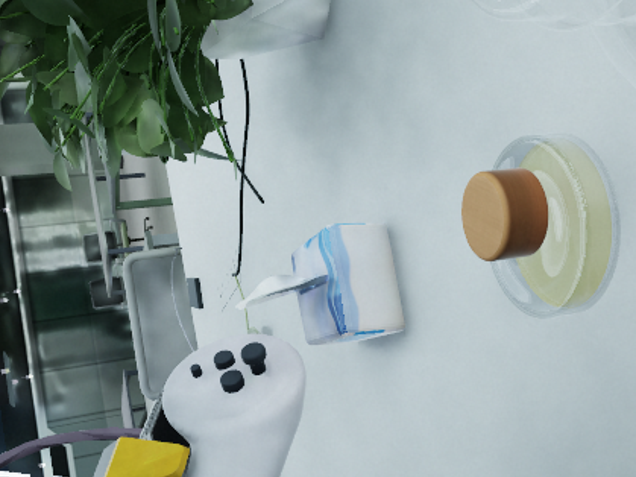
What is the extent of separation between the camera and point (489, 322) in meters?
0.509

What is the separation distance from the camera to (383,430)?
734 mm

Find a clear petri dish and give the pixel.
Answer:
[583,225]

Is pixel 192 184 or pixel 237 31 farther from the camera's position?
pixel 192 184

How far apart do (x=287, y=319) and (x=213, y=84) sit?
0.436 meters

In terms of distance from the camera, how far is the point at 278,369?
33.8cm

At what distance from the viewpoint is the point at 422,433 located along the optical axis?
25.19 inches

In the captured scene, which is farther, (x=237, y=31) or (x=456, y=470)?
(x=237, y=31)

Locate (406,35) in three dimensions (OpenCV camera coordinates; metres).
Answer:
(0.069, -0.155, 0.591)

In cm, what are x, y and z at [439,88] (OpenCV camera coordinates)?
(8.9, -10.7, 54.7)

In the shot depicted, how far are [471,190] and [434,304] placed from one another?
19.4cm

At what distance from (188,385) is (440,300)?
283mm

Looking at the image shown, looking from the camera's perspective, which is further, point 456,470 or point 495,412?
point 456,470

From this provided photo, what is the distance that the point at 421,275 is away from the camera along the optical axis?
60.9 cm

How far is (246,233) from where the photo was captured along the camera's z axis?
124.3cm

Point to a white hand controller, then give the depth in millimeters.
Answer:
(231,432), 311 millimeters

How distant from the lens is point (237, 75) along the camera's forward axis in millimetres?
1162

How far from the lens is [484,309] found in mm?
514

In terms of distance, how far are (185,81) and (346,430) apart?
0.426 m
